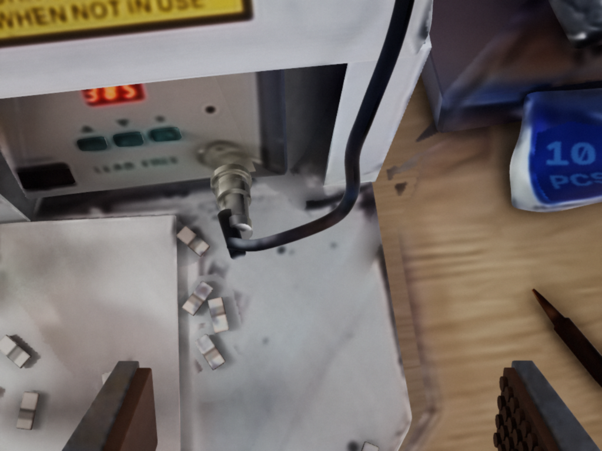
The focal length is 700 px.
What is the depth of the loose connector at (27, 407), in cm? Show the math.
Actual size ≈ 1.5 cm
Opposite edges: (23, 429), (31, 392)
Size in pixels = √((31 - 23)² + (429 - 392)²) = 38 px
Distance from the camera = focal length × actual size / size in pixels = 700 × 1.5 / 38 = 27.6 cm
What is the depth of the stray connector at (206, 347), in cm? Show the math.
Actual size ≈ 1.5 cm
Opposite edges: (200, 337), (219, 366)
Size in pixels = √((219 - 200)² + (366 - 337)²) = 35 px
Distance from the camera = focal length × actual size / size in pixels = 700 × 1.5 / 35 = 30.0 cm
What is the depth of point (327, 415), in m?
0.309
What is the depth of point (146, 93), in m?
0.272
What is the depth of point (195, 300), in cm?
31.7
